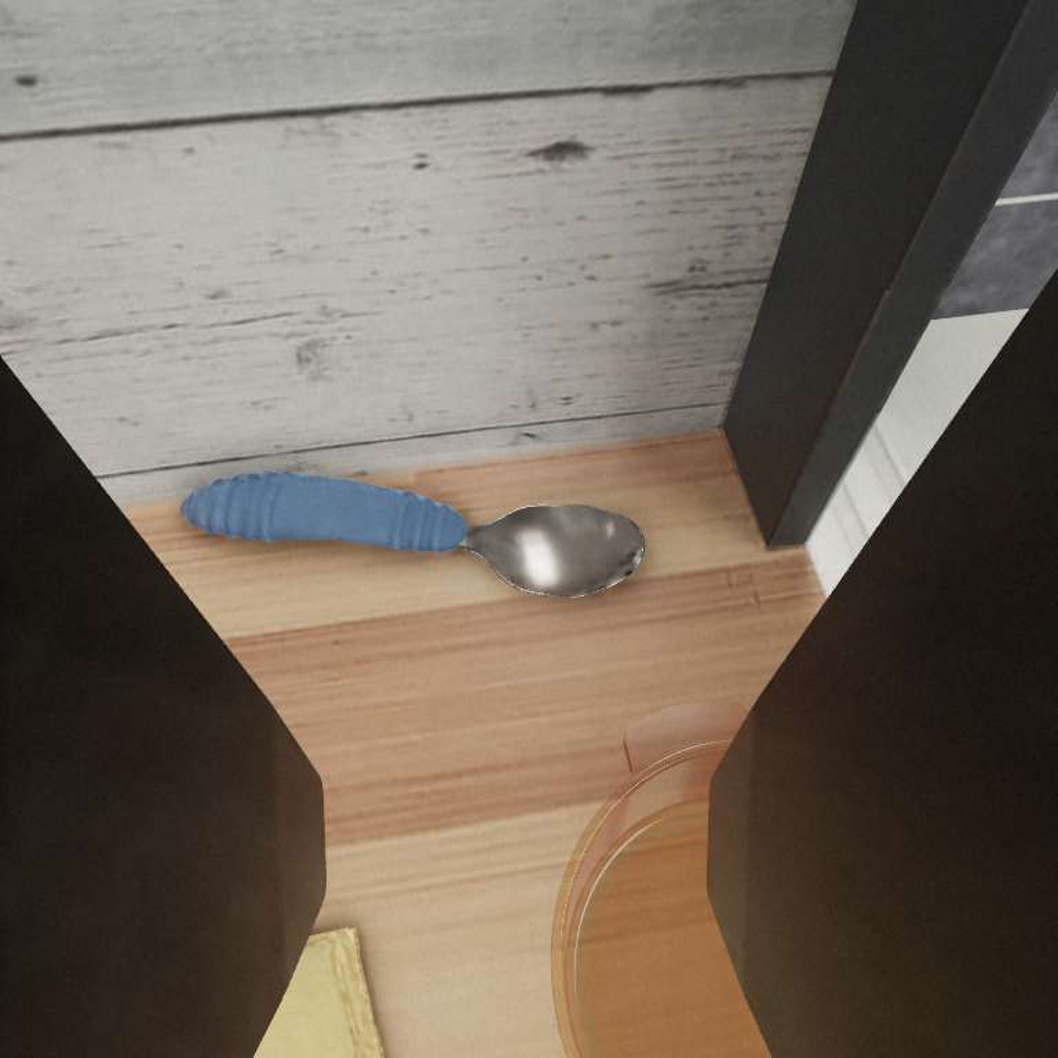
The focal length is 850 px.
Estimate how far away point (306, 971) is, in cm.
18.4
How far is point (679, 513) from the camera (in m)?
0.259
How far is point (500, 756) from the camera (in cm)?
21.9
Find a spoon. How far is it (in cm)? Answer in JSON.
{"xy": [586, 568], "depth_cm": 24.5}
